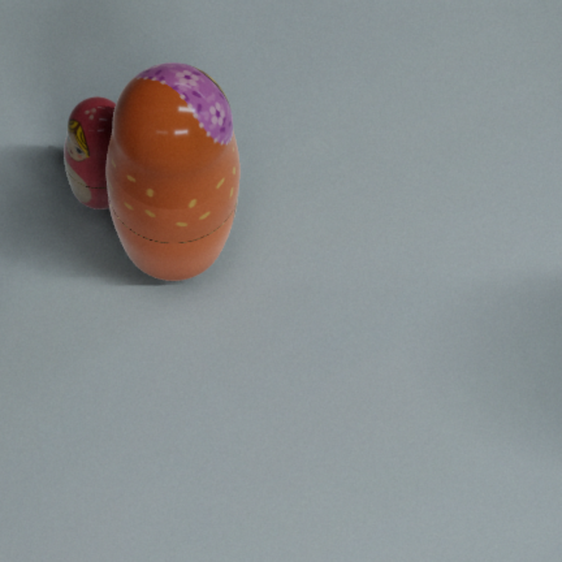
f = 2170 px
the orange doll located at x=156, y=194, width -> 40 millimetres.
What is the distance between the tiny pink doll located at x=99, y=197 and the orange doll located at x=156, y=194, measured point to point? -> 60 millimetres.
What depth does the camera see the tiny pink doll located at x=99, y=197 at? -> 713 millimetres.
